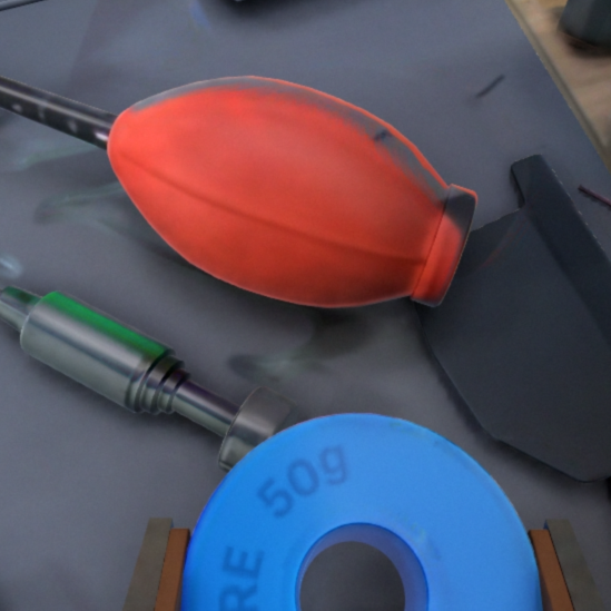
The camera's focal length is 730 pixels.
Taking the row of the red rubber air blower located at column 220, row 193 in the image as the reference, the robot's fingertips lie below it.
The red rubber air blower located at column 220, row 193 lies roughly 0.09 m from the fingertips.
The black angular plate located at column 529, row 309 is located 0.10 m from the end effector's fingertips.
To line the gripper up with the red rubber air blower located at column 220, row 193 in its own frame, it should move 0.03 m left and 0.03 m up.
